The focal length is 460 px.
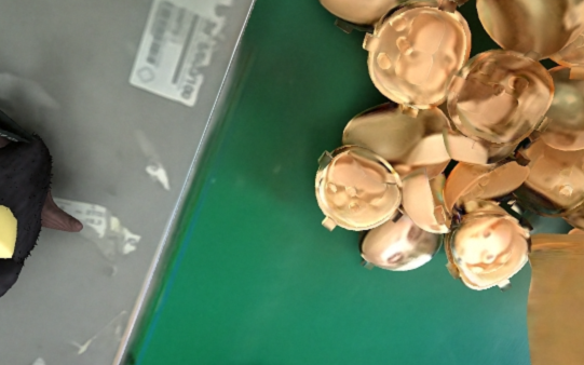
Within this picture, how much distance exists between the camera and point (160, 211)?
250 millimetres

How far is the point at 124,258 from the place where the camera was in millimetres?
258

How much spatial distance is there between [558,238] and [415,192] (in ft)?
0.413

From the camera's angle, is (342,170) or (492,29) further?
(342,170)

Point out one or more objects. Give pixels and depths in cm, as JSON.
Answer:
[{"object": "black plush bull toy", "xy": [9, 189], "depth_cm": 19.7}]

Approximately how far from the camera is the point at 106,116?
22.5cm

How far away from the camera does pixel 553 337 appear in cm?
20.4

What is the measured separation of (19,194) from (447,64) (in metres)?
0.213

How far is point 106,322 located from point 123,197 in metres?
0.083

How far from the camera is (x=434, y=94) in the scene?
247 mm

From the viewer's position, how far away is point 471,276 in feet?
1.000

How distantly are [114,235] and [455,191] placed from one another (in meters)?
0.195

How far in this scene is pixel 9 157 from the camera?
19.8 centimetres

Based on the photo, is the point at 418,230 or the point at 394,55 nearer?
the point at 394,55

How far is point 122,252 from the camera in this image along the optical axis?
0.257m

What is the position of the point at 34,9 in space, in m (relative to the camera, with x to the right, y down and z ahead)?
(-0.109, -0.074, 0.202)

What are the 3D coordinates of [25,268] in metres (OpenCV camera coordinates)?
(-0.141, 0.045, 0.251)

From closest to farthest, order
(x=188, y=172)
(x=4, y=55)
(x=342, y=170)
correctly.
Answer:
(x=4, y=55) → (x=188, y=172) → (x=342, y=170)
